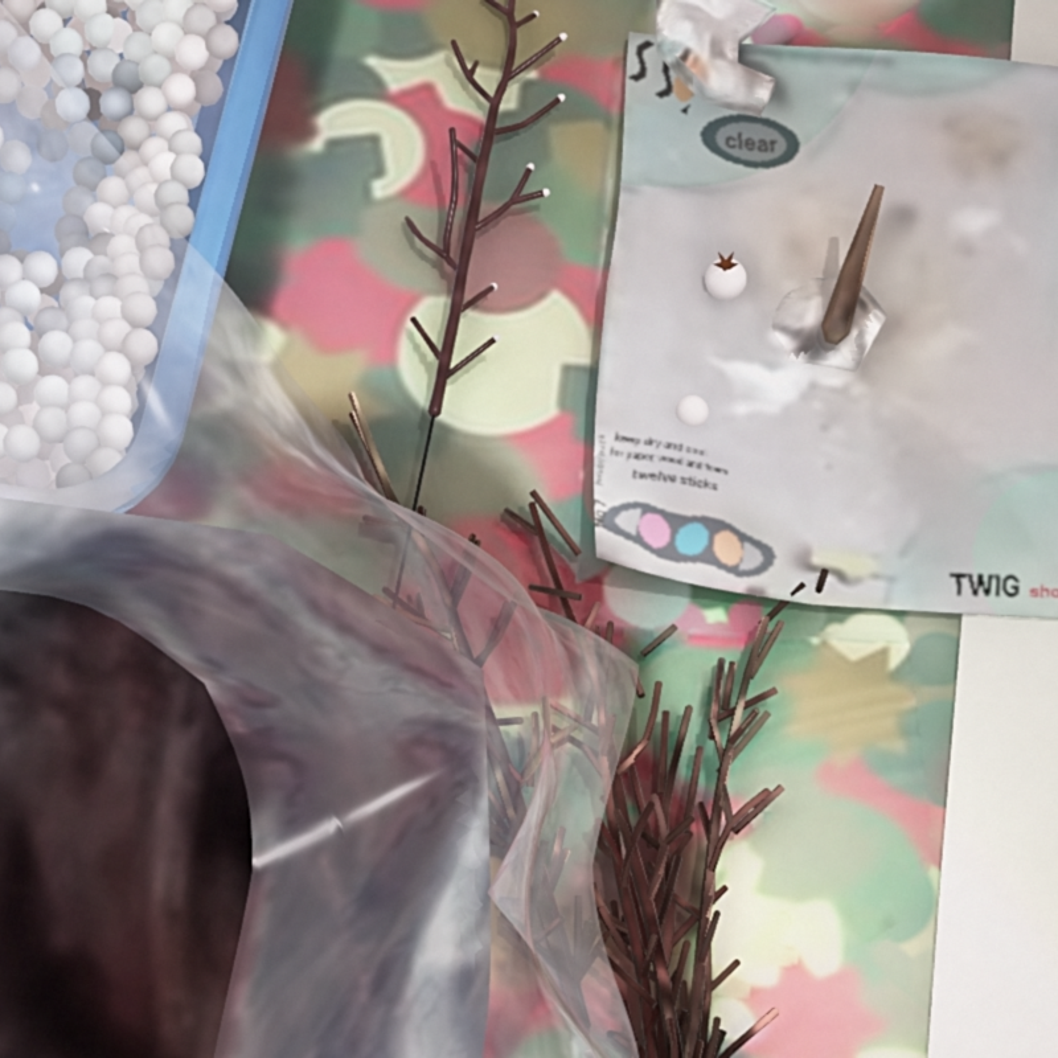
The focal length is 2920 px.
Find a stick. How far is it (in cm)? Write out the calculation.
Position in the image: (837, 314)
Edge pixels: (831, 343), (876, 183)
Span in the image = sqrt((876 - 831)**2 + (343 - 183)**2) = 166 px
True span ~ 4.8 cm
Depth = focal length * true span / span in the image = 2920 * 4.8 / 166 = 84.4 cm
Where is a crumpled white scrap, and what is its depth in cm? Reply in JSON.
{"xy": [708, 46], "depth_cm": 92.2}
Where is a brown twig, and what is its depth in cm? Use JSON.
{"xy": [463, 254], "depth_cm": 89.2}
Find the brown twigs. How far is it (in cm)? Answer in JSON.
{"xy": [667, 988], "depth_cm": 76.8}
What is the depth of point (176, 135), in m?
0.90
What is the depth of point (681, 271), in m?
0.89
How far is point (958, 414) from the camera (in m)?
0.86
